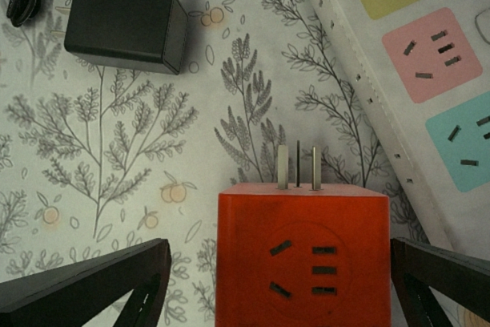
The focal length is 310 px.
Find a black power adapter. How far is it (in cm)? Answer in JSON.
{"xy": [114, 32], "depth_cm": 14.5}
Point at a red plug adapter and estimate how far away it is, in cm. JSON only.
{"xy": [295, 236], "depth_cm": 10.2}
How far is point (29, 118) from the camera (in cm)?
17.1
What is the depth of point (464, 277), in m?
0.077
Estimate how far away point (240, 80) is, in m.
0.168
